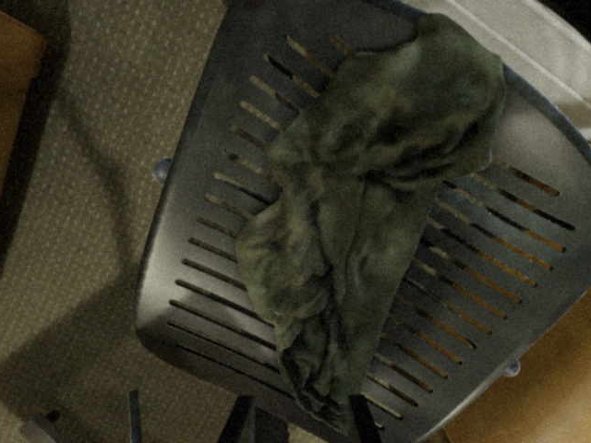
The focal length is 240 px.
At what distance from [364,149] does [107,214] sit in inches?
33.04

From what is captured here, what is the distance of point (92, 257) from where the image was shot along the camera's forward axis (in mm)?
799

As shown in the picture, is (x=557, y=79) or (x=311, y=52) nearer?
(x=311, y=52)

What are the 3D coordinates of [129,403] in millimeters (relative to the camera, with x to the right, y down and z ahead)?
(-302, 337, 460)

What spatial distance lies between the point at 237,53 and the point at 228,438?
0.277m

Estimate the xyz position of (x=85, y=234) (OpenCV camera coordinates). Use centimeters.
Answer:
(-65.0, 4.0, 78.5)

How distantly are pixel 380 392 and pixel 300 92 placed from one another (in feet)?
1.233

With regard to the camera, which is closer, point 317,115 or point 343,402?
point 317,115

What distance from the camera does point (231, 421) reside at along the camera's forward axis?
3.37 inches

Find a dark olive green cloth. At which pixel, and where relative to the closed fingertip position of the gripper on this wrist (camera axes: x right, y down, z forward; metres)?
(421, 113), offset (0.121, -0.189, 0.121)

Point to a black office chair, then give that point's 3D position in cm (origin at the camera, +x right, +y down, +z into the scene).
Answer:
(545, 133), at (26.4, -9.3, 23.3)

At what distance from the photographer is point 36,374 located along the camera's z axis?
0.896m

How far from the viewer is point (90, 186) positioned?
75.4 cm

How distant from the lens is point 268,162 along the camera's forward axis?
0.267m

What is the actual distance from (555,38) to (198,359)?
0.727 metres

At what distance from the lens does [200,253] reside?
27.5cm

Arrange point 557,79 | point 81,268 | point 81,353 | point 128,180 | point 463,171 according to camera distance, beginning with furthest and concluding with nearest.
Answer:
point 81,353, point 81,268, point 128,180, point 557,79, point 463,171

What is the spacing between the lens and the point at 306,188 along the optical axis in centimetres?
24.6

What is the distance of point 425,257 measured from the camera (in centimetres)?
29.0
